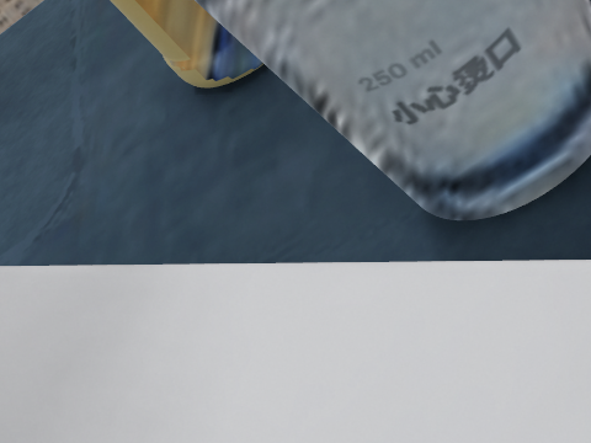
Q1. What is the depth value of point (25,327)?
1. 101 mm
2. 162 mm
3. 39 mm
4. 63 mm
A1. 2.

Q2. For point (26,341) and point (294,359), which is farther from the camera?
1. point (294,359)
2. point (26,341)
A2. 2.

Q3. What depth does the camera see point (21,414) at?
1. 251 mm
2. 148 mm
3. 87 mm
A3. 2.

Q4. What distance is point (307,284) from the camera at?
1. 131 mm
2. 80 mm
A4. 1.

Q5. is the camera less than 60 mm away from point (303,358)
1. Yes
2. No
A5. 2.

Q6. Point (477,123) — depth?
1. 398 mm
2. 223 mm
3. 125 mm
A6. 2.

